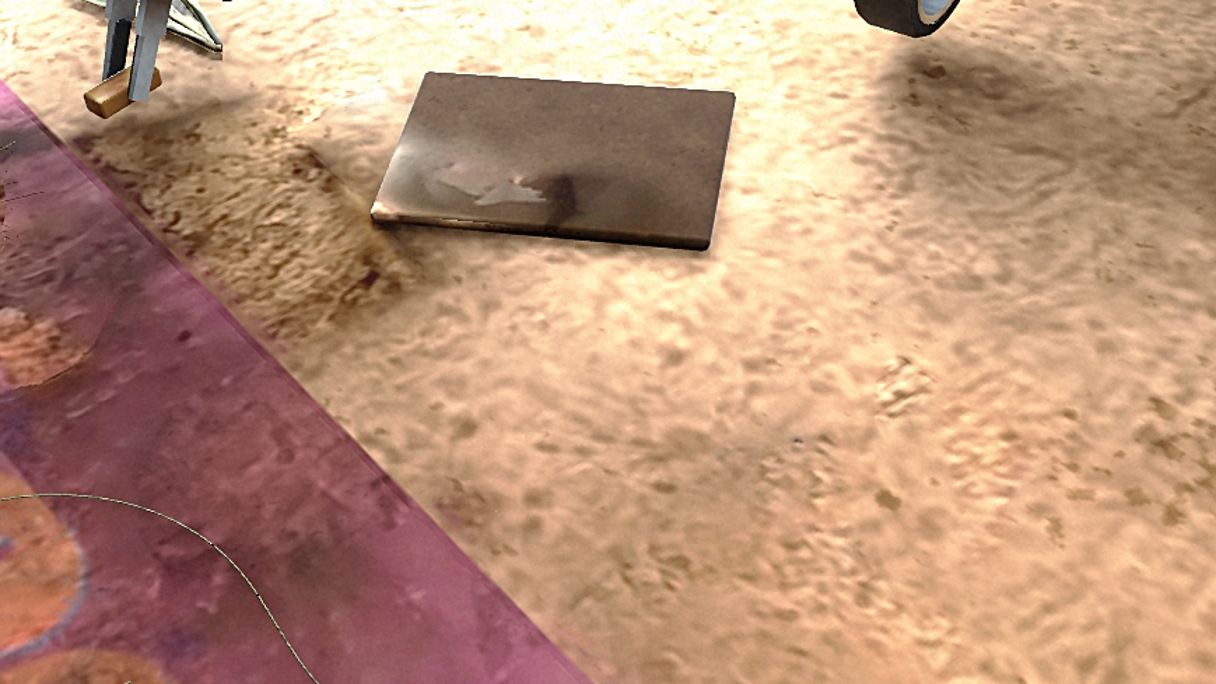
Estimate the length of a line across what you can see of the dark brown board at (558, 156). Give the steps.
Actual span ≈ 23.4 cm
Edges: (397, 142), (723, 171)
Apparent span = √((723 - 397)² + (171 - 142)²) = 327 px
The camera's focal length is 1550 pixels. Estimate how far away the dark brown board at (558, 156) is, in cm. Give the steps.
Depth = focal length × actual span / apparent span = 1550 × 23.4 / 327 = 110.9 cm
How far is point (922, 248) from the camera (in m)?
1.02
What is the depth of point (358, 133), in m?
1.15
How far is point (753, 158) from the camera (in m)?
1.09
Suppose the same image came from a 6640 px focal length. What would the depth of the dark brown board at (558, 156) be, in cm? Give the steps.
Depth = focal length × actual span / apparent span = 6640 × 23.4 / 327 = 475.2 cm
